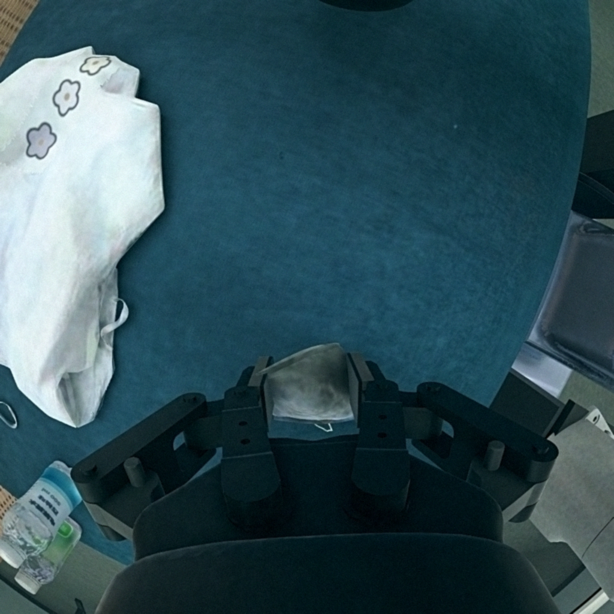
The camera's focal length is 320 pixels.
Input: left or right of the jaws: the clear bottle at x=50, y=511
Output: Left.
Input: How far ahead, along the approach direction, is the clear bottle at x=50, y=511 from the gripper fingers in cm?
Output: 2.3 cm or so.
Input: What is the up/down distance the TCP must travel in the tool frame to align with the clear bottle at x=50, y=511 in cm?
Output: That's 20.0 cm down, gripper frame.
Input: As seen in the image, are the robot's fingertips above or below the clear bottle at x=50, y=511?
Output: The robot's fingertips appear above the clear bottle at x=50, y=511 in the image.
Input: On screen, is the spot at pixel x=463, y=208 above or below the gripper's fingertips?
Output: In the photo, the spot at pixel x=463, y=208 is above the gripper's fingertips.
